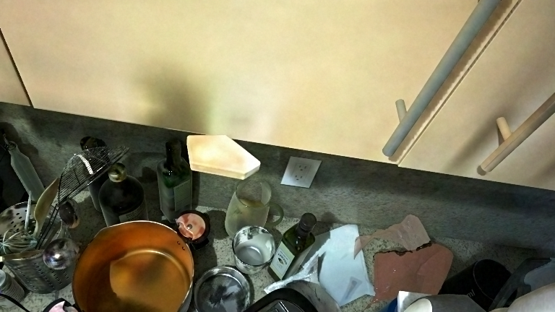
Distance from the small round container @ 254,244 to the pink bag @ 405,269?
367 millimetres.
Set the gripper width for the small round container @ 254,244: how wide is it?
100 millimetres.
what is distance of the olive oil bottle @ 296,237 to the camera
771 millimetres.
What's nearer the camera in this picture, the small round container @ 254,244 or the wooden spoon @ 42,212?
The wooden spoon.
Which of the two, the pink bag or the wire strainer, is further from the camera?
The pink bag.
